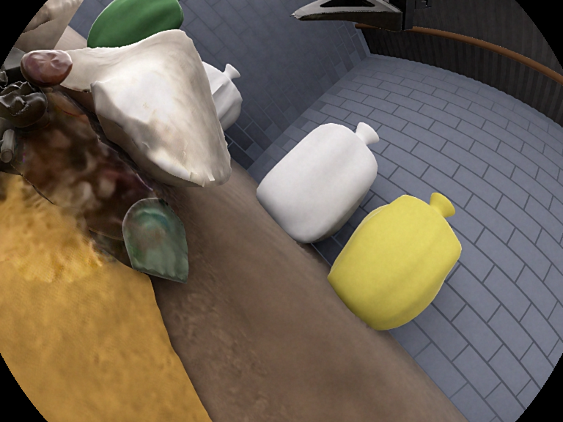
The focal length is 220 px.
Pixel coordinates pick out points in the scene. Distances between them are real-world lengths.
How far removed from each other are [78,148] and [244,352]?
38.5 cm

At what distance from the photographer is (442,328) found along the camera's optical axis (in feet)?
3.06

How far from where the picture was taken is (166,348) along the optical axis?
0.478 feet

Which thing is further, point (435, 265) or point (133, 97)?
point (435, 265)

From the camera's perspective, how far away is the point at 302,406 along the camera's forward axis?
200 mm

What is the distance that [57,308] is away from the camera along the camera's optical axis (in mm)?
83

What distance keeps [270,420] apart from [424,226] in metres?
0.90

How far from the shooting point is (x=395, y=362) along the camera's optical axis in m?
0.65

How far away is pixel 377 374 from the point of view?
1.443 ft

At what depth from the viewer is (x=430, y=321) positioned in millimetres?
997

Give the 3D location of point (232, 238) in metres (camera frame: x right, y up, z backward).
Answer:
(-0.121, -0.068, -0.529)

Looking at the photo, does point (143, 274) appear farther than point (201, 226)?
No

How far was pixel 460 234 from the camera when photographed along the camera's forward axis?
1.10 metres

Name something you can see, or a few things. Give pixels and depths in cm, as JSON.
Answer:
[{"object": "grey-green rounded slab", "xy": [156, 229], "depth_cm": 21.7}, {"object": "large off-white wedge", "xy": [176, 109], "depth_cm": 20.2}]

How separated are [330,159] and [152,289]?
3.529ft

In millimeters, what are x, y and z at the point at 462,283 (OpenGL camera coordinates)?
(1133, -453, -977)

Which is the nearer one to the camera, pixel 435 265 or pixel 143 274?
pixel 143 274

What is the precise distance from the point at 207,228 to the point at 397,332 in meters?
1.31
